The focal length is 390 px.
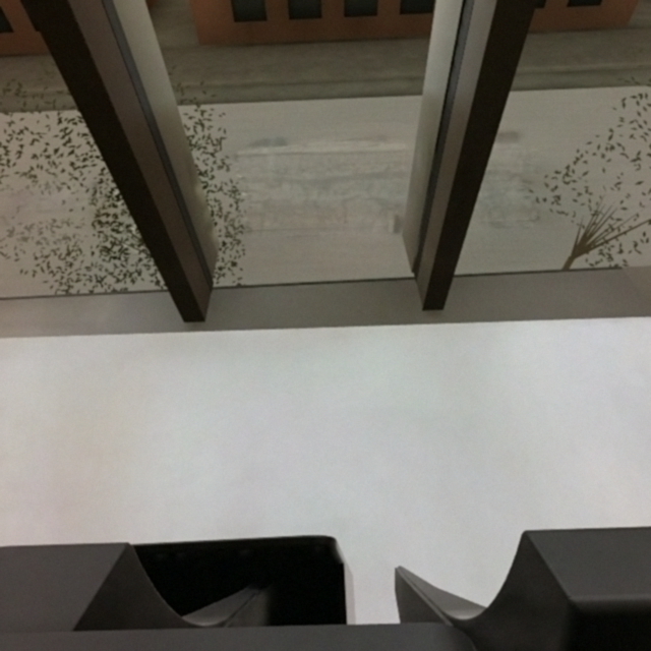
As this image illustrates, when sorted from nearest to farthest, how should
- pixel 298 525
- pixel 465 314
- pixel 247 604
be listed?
pixel 247 604 < pixel 298 525 < pixel 465 314

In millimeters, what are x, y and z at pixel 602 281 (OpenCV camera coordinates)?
(924, -147, 1314)

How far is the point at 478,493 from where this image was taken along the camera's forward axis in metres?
0.300

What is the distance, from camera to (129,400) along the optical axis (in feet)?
1.182

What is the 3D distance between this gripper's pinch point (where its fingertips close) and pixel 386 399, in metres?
0.215

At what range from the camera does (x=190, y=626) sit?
0.067 meters

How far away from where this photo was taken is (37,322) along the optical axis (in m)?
1.283

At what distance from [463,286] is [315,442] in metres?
1.121

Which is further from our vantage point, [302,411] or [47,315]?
[47,315]

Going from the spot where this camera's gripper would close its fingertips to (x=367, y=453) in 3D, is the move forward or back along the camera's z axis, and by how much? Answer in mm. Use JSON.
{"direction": "forward", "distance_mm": 178}

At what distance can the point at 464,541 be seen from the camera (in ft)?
0.919

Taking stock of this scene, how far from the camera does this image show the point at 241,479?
0.312 metres

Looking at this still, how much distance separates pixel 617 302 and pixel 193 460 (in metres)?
1.406

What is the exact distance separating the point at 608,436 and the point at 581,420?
0.022m

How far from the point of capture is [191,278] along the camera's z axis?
3.781ft

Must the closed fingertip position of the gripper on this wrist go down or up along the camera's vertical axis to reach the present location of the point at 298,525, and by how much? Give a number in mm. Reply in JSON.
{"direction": "down", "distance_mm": 55}

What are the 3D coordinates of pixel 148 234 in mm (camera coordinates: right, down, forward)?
(-445, -228, 989)

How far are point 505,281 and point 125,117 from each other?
1.173m

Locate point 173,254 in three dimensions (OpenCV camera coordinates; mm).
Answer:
(-402, -187, 1042)

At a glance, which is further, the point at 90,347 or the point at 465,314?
the point at 465,314

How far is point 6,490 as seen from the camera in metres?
0.313

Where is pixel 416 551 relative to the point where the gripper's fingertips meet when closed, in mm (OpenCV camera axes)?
(59, 67, 133)

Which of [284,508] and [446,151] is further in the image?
[446,151]

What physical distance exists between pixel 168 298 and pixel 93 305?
9.85 inches

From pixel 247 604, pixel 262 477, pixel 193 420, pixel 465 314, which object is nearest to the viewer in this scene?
pixel 247 604

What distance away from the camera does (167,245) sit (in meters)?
1.018

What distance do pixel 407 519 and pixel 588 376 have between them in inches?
8.46
